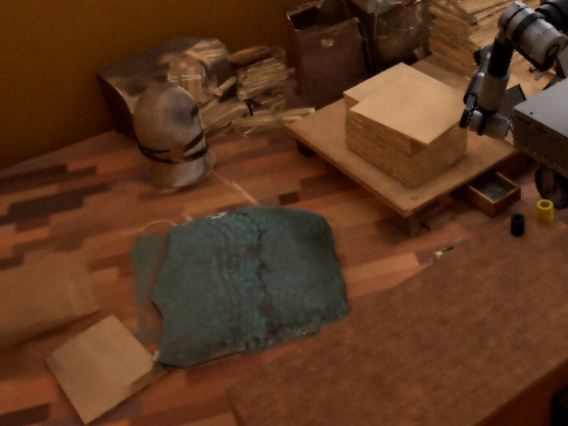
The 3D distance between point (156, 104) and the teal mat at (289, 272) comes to 0.78 m.
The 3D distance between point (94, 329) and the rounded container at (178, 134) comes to 0.74 m.
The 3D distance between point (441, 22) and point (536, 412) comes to 1.72 m.
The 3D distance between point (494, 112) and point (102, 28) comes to 1.58 m.
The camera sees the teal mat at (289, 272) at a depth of 2.55 m.
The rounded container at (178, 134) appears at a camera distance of 2.93 m.
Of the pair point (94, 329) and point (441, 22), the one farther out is point (441, 22).
